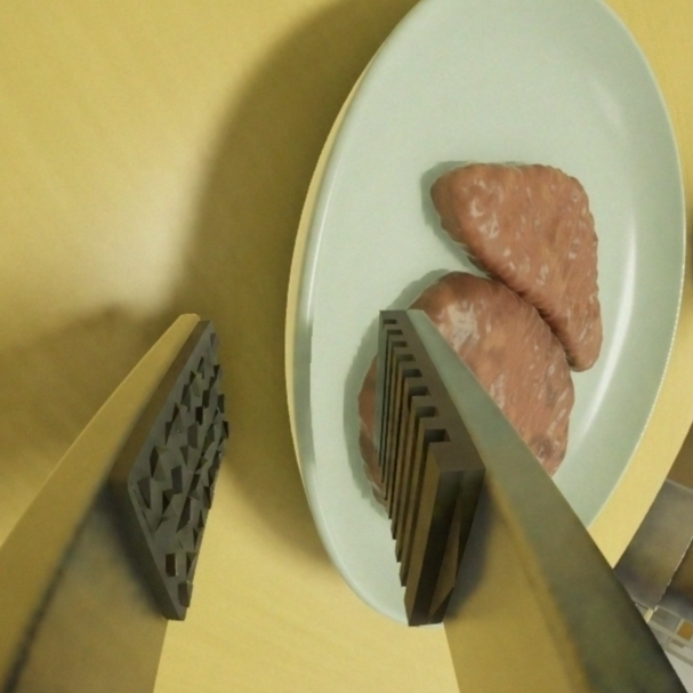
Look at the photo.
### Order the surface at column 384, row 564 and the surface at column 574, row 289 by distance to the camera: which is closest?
surface at column 384, row 564

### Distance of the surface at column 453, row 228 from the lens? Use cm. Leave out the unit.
11.1

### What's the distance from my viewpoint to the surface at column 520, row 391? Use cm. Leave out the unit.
13.7

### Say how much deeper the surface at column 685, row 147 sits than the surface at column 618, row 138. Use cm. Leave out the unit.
10.1

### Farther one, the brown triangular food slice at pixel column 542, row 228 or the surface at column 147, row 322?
brown triangular food slice at pixel column 542, row 228

